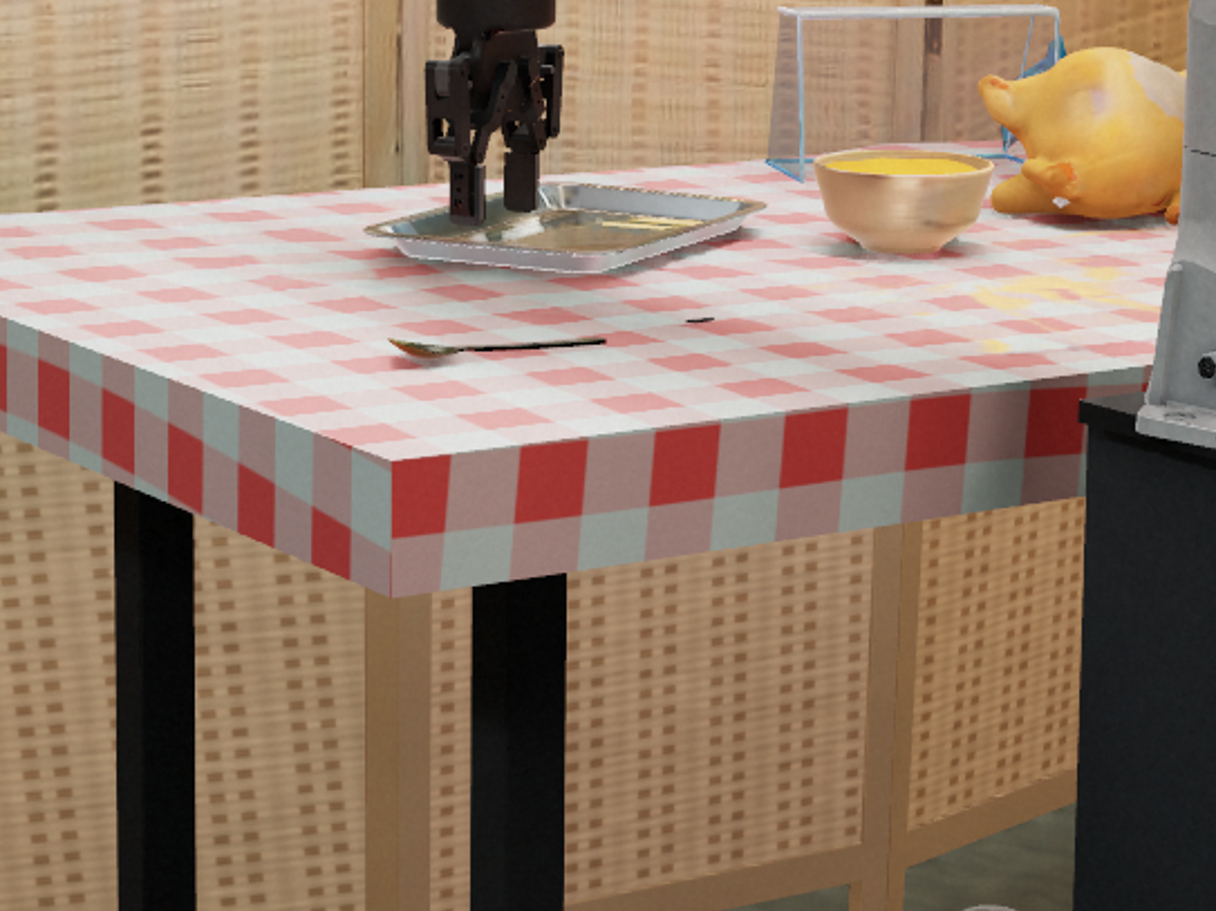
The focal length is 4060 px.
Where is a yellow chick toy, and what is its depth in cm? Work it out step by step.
Position in the image: (1080, 137)
Edges: (1076, 214), (1084, 49)
Apparent size = sqrt((1084 - 1076)**2 + (214 - 49)**2) = 165 px
Actual size ~ 11.2 cm
Distance = focal length * actual size / apparent size = 4060 * 11.2 / 165 = 275.6 cm
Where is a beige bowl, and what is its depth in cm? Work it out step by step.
Position in the image: (934, 198)
Edges: (822, 201), (983, 201)
Apparent size = 983 - 822 = 161 px
Actual size ~ 10.3 cm
Distance = focal length * actual size / apparent size = 4060 * 10.3 / 161 = 259.7 cm
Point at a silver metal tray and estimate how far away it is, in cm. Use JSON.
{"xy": [643, 215], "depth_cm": 275.5}
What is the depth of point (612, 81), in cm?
321.7
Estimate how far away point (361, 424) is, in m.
2.090
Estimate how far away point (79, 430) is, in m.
2.308
